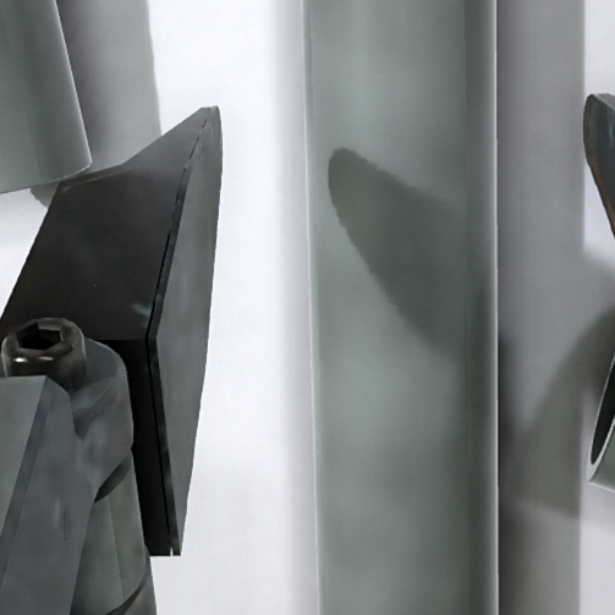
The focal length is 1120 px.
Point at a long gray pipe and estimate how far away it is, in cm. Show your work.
Pixel: (427, 467)
Endpoints: (305, 176), (496, 175)
Size in pixels = √((496 − 305)² + (176 − 175)²) = 191 px
Actual size ≈ 2.6 cm
Distance = focal length × actual size ÷ size in pixels = 1120 × 2.6 ÷ 191 = 15.2 cm
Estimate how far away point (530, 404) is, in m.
0.17
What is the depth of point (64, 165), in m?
0.17
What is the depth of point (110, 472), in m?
0.07
